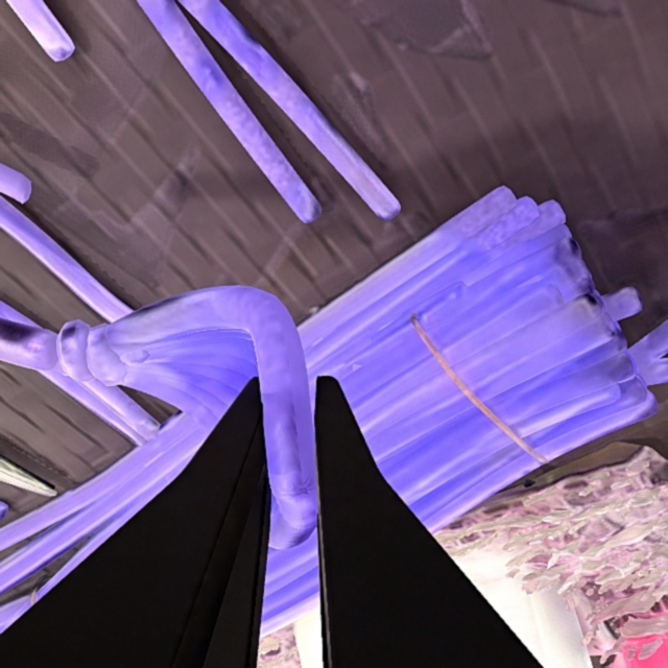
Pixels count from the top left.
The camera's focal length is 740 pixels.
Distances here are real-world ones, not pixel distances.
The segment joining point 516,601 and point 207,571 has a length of 0.244m.
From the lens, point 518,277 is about 0.200m away.
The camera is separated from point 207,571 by 0.073m.
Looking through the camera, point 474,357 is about 0.200m away.
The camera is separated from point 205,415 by 0.142m.
